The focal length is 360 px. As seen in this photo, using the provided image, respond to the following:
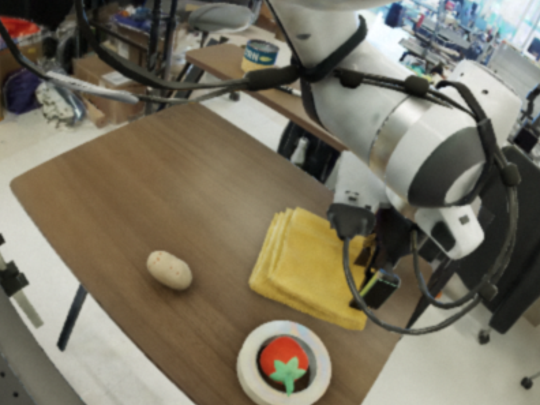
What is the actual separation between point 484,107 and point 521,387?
1722 mm

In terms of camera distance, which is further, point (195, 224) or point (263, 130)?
point (263, 130)

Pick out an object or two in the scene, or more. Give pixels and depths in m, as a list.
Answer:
- tape roll (323, 367): 0.397 m
- beige potato (180, 274): 0.432 m
- red tomato (287, 370): 0.366 m

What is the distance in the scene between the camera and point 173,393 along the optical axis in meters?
0.957

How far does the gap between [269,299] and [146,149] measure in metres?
0.360

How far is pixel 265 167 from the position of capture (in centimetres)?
67.9

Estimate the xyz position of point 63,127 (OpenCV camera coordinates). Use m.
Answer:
(-1.094, -0.423, 1.675)

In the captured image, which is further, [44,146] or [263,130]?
[263,130]

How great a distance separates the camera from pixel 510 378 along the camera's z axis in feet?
4.227

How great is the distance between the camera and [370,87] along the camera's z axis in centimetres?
27.6

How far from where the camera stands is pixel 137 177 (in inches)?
22.65

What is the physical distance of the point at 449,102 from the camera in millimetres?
250

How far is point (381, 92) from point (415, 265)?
18.0 centimetres

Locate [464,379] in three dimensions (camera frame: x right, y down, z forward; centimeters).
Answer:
(83.7, 72.8, 123.6)

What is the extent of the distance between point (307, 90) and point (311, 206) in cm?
33.6

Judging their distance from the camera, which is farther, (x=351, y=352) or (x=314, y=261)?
(x=314, y=261)

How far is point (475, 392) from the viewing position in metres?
1.203

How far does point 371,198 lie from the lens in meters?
0.377
